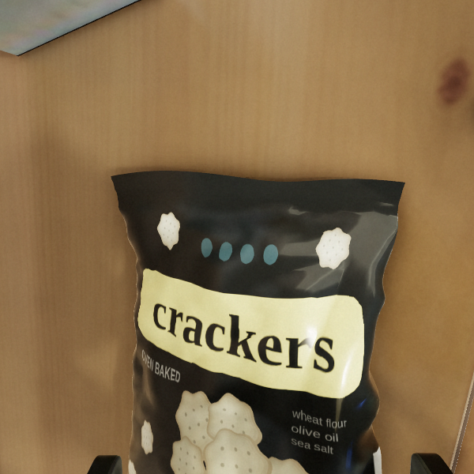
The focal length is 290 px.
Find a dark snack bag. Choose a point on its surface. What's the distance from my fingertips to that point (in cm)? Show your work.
Where the fingertips would meet: at (264, 444), depth ≈ 9.8 cm
Dark snack bag: at (239, 263), depth ≈ 10.0 cm
Ahead = object depth - fingertip depth = 10.0 - 9.8 = 0.2 cm
Right of the fingertips ≈ -0.8 cm
Down from the fingertips ≈ -6.1 cm
Straight-line distance = √(ahead² + right² + down²) = √(0.2² + (-0.8)² + (-6.1)²) = 6.2 cm
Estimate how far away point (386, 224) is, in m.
0.10
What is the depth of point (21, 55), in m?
0.17
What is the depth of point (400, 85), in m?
0.10
